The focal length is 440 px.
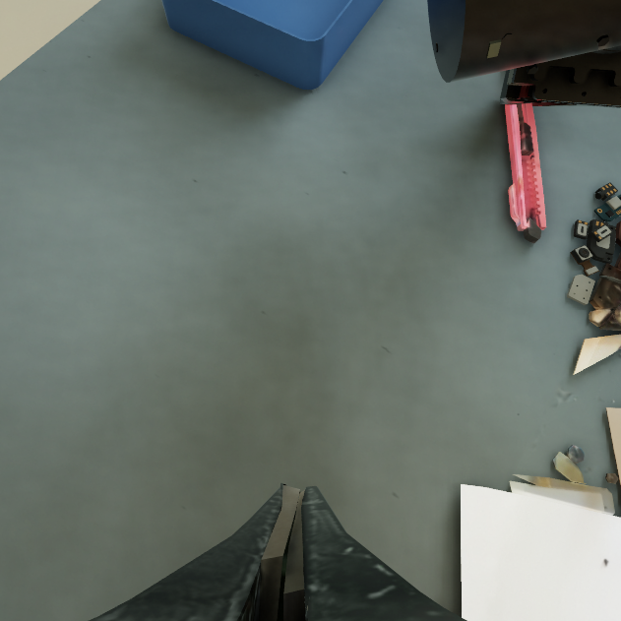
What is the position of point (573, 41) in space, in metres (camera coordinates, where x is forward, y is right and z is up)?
(0.137, 0.082, 0.083)

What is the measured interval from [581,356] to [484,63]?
180 millimetres

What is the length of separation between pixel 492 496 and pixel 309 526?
0.187 meters

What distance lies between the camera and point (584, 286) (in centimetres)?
26.8

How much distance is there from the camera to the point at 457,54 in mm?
141

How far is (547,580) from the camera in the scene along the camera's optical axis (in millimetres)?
212

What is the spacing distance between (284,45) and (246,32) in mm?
30

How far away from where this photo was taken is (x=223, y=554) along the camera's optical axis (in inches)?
2.37

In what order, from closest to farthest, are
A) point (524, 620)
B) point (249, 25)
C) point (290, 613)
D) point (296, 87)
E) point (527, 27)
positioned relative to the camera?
point (290, 613)
point (527, 27)
point (524, 620)
point (249, 25)
point (296, 87)

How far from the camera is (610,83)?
0.739ft

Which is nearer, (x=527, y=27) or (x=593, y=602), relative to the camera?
(x=527, y=27)

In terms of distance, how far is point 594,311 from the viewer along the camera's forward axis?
0.860 ft

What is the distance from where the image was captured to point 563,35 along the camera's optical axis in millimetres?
134

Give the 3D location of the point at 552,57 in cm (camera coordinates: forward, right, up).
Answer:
(14.6, 8.0, 8.3)

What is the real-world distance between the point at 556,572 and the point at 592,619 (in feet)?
0.078

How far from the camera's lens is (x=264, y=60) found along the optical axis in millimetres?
309

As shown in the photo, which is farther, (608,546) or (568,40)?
(608,546)

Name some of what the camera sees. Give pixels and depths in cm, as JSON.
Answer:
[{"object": "pink utility knife", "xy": [532, 206], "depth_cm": 28.4}, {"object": "pale yellow fragment", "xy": [563, 468], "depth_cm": 23.1}, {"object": "cream pointed shard", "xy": [609, 342], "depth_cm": 25.4}]
